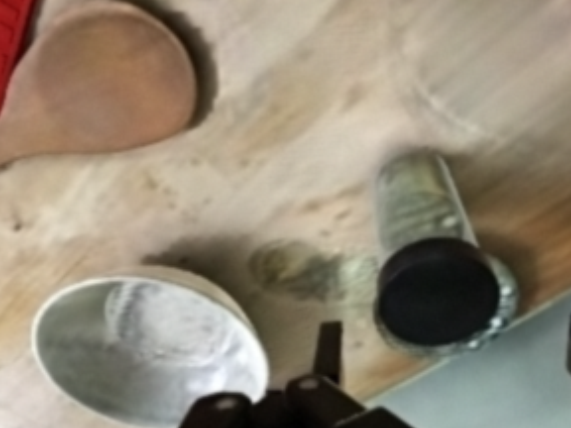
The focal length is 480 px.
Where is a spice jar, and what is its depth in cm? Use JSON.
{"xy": [427, 207], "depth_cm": 21.5}
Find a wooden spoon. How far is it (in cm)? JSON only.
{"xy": [92, 54], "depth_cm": 23.4}
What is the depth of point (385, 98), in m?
0.254
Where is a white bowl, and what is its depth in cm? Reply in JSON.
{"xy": [131, 335], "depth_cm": 34.6}
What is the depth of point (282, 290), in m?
0.334
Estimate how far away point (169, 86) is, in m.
0.242
